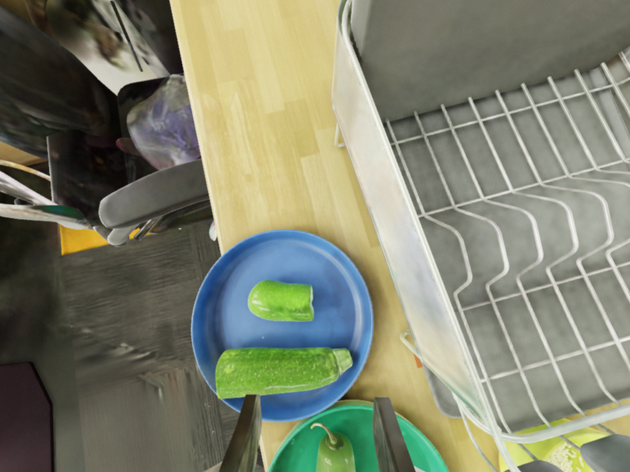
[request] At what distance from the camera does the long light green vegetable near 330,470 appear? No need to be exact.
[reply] 7 in
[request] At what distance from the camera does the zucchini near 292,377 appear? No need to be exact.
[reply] 7 in
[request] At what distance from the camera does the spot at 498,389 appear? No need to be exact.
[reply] 8 in
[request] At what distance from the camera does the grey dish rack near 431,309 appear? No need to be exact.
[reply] 5 in
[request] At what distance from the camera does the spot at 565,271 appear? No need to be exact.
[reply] 8 in
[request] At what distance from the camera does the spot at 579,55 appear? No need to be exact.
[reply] 8 in
